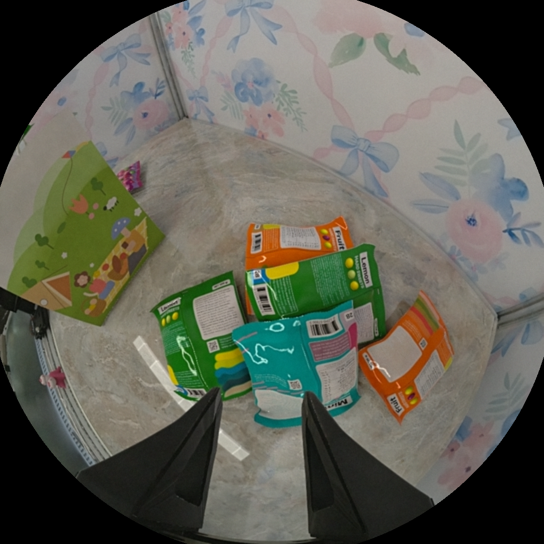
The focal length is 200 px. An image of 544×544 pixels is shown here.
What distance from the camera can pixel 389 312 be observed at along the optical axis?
0.248m

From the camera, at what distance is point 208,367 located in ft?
0.649

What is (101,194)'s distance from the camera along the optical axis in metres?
0.164

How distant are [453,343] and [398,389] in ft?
0.527

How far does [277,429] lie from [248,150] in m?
0.534

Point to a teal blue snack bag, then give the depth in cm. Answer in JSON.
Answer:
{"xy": [293, 353], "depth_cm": 17.4}

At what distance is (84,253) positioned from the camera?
17.2 centimetres

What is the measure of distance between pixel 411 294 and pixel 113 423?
0.548 metres

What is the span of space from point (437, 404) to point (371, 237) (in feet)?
1.018

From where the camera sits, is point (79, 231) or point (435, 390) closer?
point (79, 231)

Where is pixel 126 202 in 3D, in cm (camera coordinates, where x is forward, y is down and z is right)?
(20.7, -9.6, -20.0)

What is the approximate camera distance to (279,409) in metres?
0.190

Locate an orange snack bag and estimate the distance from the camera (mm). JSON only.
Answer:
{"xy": [411, 348], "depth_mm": 189}

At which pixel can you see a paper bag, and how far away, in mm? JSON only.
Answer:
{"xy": [98, 243], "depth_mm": 187}

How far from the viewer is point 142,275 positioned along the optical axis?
0.936 feet

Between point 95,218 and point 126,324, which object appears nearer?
point 95,218

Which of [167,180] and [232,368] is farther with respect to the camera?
[167,180]

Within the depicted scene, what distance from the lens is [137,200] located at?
358 mm

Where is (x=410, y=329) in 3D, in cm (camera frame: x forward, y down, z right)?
(19.9, 7.3, 17.7)

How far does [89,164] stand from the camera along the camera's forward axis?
12.9 cm
